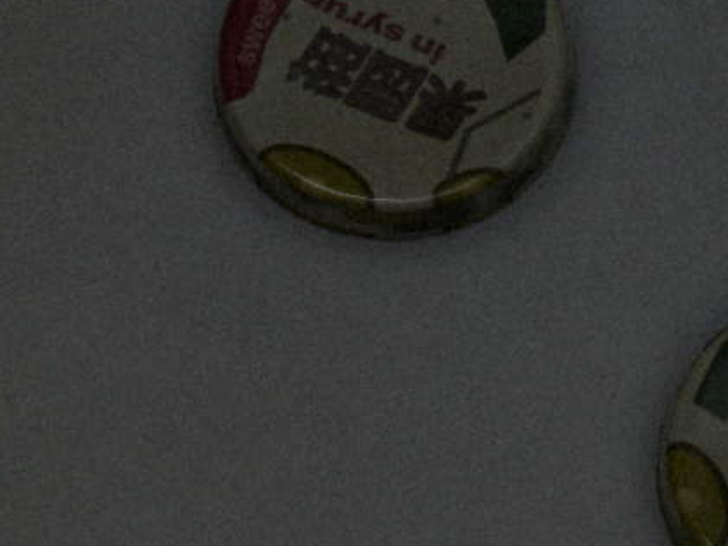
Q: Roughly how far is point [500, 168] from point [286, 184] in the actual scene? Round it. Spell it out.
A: Three centimetres
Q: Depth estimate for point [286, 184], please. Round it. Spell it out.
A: Fifty-seven centimetres
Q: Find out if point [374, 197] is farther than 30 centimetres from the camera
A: Yes
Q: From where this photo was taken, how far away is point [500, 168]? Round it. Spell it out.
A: Fifty-seven centimetres
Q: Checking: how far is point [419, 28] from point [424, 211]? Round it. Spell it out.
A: Three centimetres
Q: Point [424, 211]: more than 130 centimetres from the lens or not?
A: No
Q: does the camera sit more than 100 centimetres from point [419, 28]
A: No
